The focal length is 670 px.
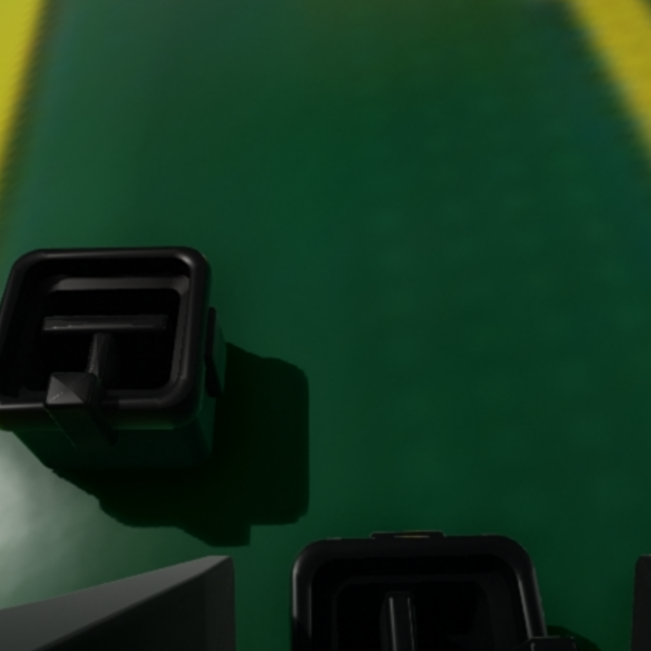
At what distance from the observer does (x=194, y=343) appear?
0.093m

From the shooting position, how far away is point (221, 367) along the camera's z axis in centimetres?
10.3

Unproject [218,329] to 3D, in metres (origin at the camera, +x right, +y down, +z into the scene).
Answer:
(-0.016, 0.001, 0.101)

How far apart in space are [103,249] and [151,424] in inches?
1.16

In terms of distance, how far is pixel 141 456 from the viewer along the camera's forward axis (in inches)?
4.07

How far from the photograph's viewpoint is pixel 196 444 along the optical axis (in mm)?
101

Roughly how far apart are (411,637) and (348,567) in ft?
0.034

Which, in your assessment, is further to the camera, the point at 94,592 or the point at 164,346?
the point at 164,346

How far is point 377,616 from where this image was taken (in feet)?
0.289

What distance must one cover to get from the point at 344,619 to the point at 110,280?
60 millimetres

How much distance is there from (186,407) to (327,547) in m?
0.027

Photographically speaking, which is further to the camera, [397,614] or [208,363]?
[208,363]

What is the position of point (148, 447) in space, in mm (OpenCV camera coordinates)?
(-26, 18, 100)

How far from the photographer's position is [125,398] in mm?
88

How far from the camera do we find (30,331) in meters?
0.099

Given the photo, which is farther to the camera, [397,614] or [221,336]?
[221,336]

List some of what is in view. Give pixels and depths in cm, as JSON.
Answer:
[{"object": "small black open box", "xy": [54, 366], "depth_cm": 10.5}]

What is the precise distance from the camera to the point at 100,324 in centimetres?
9.8
